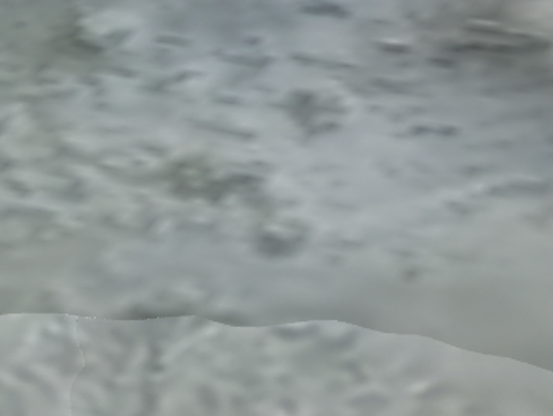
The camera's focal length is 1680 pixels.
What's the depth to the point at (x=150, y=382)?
About 28.6 cm from the camera.
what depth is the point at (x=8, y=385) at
Approximately 29.0 cm.
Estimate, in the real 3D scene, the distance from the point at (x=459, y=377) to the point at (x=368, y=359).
My estimate is 1.6 cm.
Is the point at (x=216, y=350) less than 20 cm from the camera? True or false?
False
